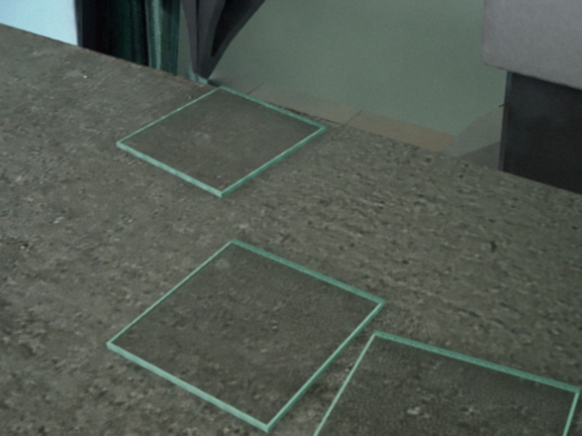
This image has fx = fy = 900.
camera depth of the spot at 558,36:
31.8 inches
the spot at 569,78 or the spot at 345,284 in front:
the spot at 345,284
the spot at 566,105 distance to camera:
33.8 inches
true distance the spot at 569,78 to the spot at 544,106:
2.2 inches
range to the spot at 544,106:
34.4 inches
